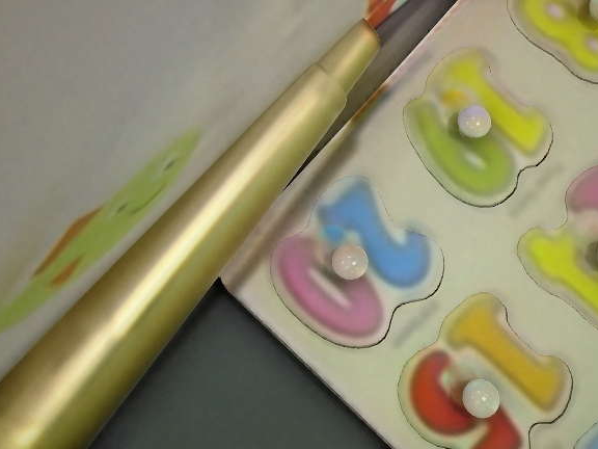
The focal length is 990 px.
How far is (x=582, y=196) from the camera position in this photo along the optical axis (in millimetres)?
313

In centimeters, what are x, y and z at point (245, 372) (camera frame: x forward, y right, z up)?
(30.4, -1.7, -4.6)

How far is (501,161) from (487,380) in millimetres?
70

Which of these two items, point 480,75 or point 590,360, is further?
point 480,75

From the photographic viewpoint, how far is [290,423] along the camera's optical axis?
0.987 ft

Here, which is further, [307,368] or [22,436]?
[307,368]

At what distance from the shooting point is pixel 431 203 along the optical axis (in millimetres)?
312

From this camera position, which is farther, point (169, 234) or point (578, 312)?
point (578, 312)

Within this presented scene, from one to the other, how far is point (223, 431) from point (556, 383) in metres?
0.102

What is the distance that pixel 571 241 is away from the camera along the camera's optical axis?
30.9 centimetres

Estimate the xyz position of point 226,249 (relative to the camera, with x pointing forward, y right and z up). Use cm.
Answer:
(28.8, -2.1, -0.7)

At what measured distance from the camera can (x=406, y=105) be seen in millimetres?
320

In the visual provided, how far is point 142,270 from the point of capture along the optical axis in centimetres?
27.6

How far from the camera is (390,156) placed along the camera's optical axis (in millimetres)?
316

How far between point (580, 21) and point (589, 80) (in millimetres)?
21

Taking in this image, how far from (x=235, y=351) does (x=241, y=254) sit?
0.030 meters

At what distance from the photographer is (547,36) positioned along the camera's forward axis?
32.6cm
